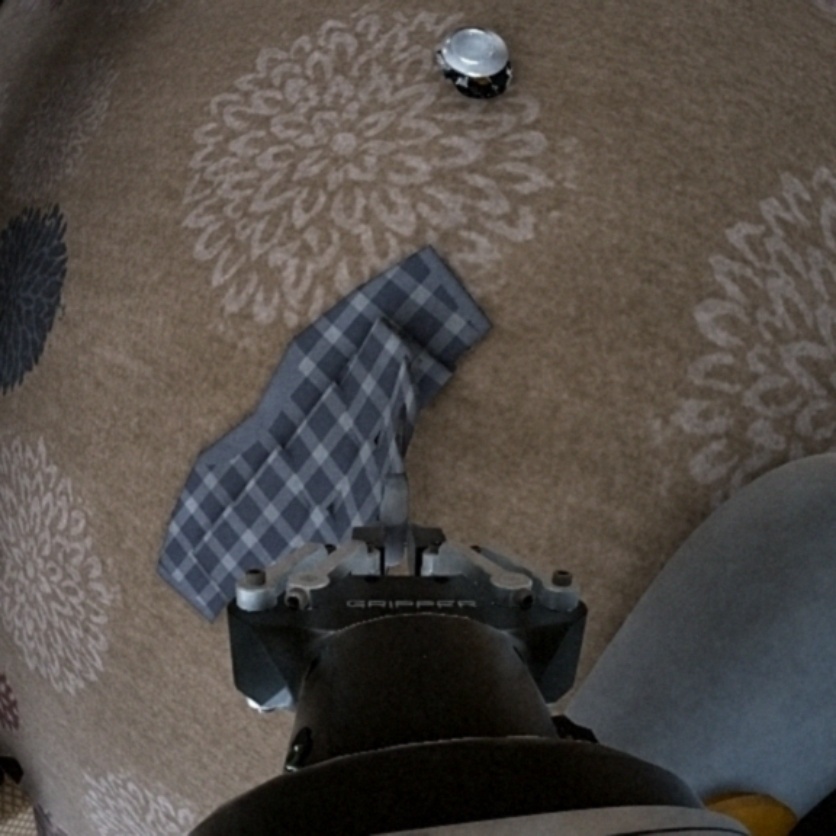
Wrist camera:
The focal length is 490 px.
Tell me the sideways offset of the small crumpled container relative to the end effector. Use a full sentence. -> The lateral offset of the small crumpled container from the gripper fingertips is 8.7 centimeters to the right.
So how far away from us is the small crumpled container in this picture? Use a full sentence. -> The picture puts the small crumpled container at a depth of 36.4 centimeters.
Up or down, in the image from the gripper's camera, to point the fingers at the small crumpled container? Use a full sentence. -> Aiming the end effector at the small crumpled container requires, in the camera image, a move up.
